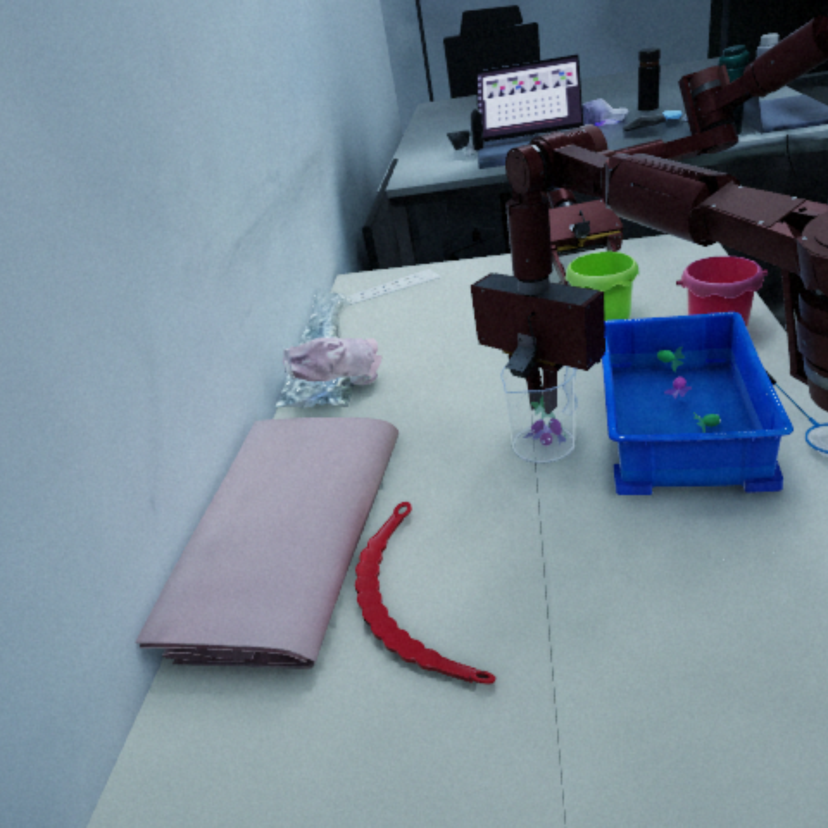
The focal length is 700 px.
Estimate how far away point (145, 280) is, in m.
0.781
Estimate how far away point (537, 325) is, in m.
0.825
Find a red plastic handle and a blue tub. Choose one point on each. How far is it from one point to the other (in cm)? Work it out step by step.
Red plastic handle: pixel (370, 587), depth: about 77.1 cm
Blue tub: pixel (721, 459), depth: about 80.1 cm
Difference across the image: about 42.5 cm
Depth difference = 80.1 - 77.1 = 3.0 cm
Distance = sqrt(difference across the image^2 + depth difference^2) = sqrt(42.5^2 + 3.0^2) = 42.6 cm
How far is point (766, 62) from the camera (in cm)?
127.5
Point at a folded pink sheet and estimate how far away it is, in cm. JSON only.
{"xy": [292, 468], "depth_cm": 91.3}
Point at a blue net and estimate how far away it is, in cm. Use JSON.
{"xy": [821, 435], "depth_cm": 86.6}
